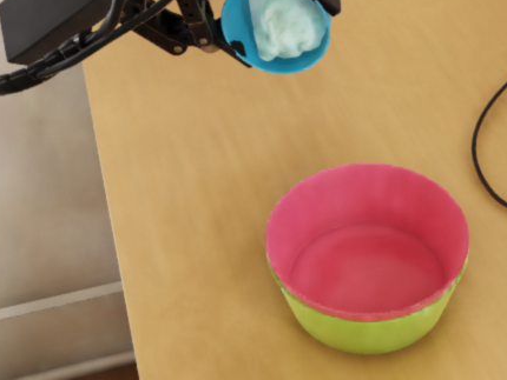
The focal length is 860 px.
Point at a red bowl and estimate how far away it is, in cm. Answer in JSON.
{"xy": [363, 260], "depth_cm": 54.3}
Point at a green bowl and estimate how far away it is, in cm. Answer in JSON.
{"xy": [320, 328], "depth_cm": 48.8}
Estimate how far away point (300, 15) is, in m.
0.58
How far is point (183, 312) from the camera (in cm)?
52.8
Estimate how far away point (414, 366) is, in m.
0.49
